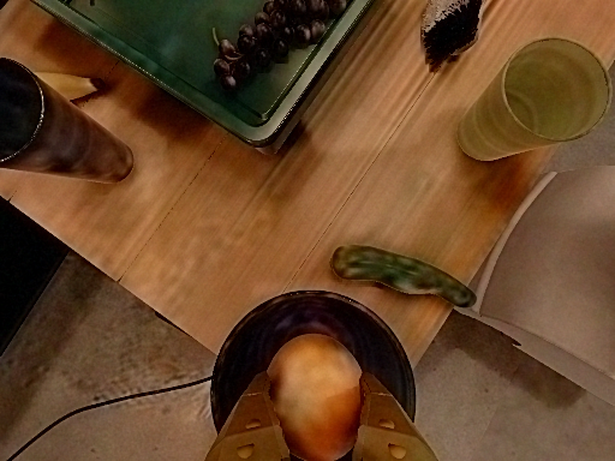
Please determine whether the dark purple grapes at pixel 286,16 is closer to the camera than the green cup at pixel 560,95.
no

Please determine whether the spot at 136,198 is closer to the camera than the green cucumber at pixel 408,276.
no

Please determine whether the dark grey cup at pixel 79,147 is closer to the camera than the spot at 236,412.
no

